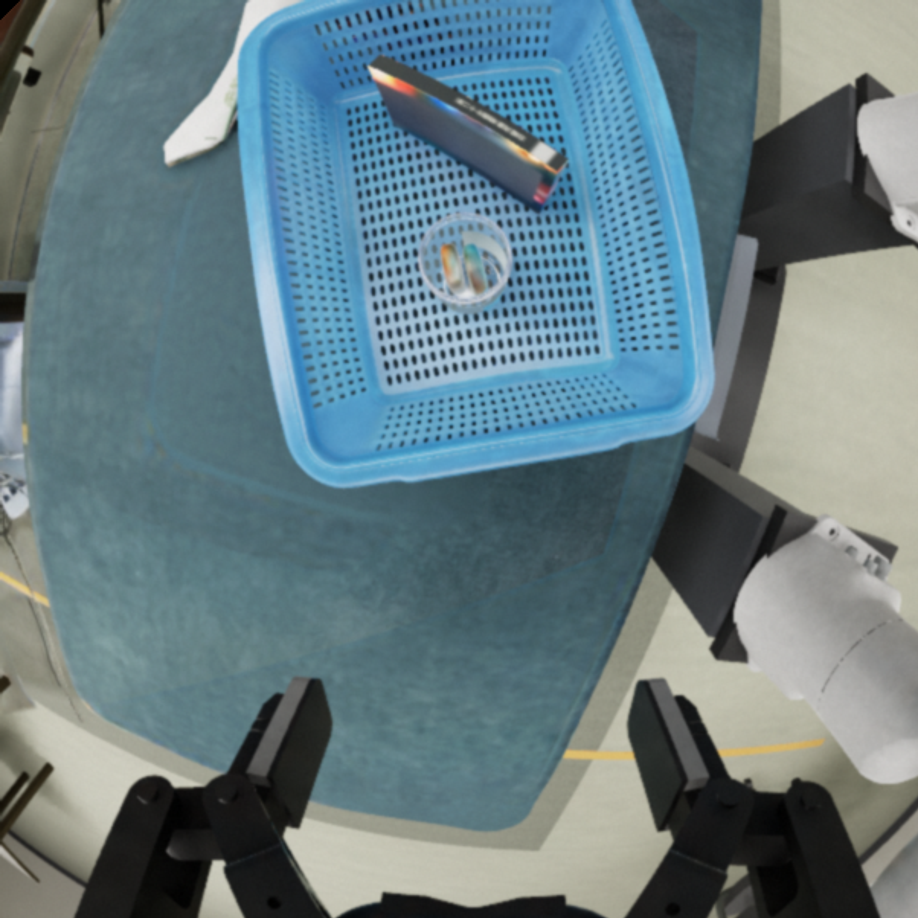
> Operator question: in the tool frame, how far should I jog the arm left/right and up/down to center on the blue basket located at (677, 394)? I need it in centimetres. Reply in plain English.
In the tool frame, pointing the fingers straight at the blue basket located at (677, 394) calls for a shift of 12.1 cm right and 6.4 cm up.
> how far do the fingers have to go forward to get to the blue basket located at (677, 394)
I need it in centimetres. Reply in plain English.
The forward distance from the fingertips along the gripper's axis to the blue basket located at (677, 394) is 17.8 cm.
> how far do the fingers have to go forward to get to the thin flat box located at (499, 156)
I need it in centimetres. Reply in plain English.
The forward distance from the fingertips along the gripper's axis to the thin flat box located at (499, 156) is 20.2 cm.
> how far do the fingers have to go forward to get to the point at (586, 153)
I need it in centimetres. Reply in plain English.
The forward distance from the fingertips along the gripper's axis to the point at (586, 153) is 25.9 cm.
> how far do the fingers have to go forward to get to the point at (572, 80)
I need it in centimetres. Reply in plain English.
The forward distance from the fingertips along the gripper's axis to the point at (572, 80) is 25.6 cm.
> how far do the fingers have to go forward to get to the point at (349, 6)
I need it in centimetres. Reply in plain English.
The forward distance from the fingertips along the gripper's axis to the point at (349, 6) is 17.3 cm.
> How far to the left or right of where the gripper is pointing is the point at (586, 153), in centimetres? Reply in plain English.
The lateral move that lines the hand up with the point at (586, 153) is 7.9 cm right.
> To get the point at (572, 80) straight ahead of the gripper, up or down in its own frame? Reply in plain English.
In gripper coordinates, pointing straight at the point at (572, 80) requires the gripper to move up.
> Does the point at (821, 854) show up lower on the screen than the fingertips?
Yes.
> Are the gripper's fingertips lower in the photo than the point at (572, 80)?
Yes.
